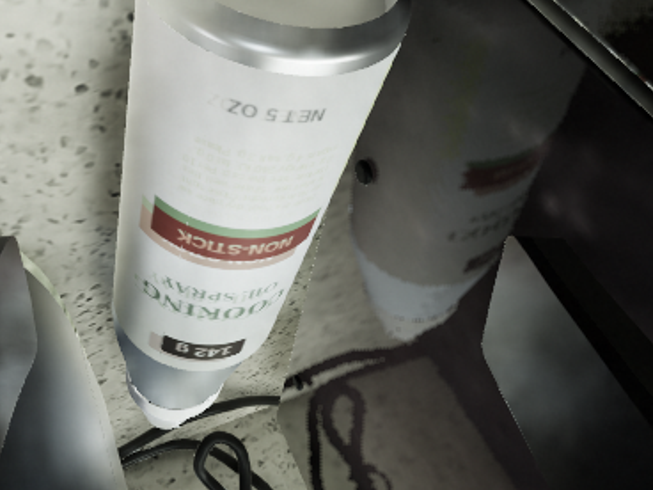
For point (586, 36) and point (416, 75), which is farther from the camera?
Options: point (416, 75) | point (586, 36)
point (416, 75)
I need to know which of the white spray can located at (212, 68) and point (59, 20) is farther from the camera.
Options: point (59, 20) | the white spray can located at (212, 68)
point (59, 20)
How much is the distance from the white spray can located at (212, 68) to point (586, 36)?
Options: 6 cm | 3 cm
6 cm
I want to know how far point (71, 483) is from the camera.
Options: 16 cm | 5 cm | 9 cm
16 cm
